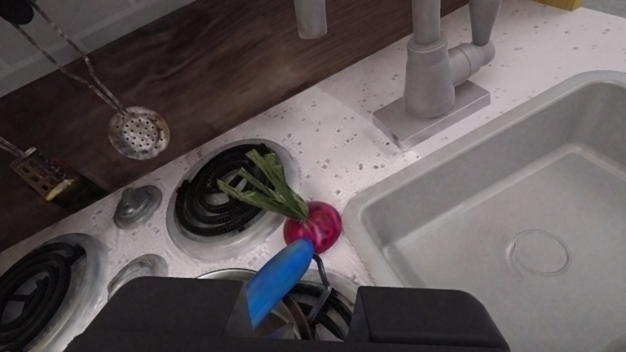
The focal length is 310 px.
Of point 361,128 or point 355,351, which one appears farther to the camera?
point 361,128

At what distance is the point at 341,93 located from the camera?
1.146 ft

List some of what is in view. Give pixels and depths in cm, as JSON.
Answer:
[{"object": "purple onion", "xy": [320, 233], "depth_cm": 22.6}, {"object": "blue handled utensil", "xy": [287, 273], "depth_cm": 13.9}, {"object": "skimmer ladle", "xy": [128, 151], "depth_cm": 27.2}, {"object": "tap lever", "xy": [485, 24], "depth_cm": 23.7}, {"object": "slotted spatula", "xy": [40, 167], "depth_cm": 26.7}, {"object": "faucet", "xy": [425, 17], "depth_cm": 21.3}]

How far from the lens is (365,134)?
29.6 cm

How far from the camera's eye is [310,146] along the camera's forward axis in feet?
1.01

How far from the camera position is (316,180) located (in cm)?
27.8

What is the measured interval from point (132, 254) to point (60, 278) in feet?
0.19

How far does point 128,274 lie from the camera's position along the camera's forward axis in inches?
9.75

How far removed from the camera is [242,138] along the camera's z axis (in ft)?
1.16

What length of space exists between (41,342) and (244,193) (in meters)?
0.22

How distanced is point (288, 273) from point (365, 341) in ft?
0.32

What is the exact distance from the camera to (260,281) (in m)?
0.14

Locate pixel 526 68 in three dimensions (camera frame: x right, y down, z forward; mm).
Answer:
(200, -100, 288)

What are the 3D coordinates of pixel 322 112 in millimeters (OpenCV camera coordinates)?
(10, -70, 338)

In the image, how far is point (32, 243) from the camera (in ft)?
1.13

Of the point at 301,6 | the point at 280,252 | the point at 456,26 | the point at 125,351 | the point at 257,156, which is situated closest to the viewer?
the point at 125,351

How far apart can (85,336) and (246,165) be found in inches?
10.04

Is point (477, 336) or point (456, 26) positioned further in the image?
point (456, 26)
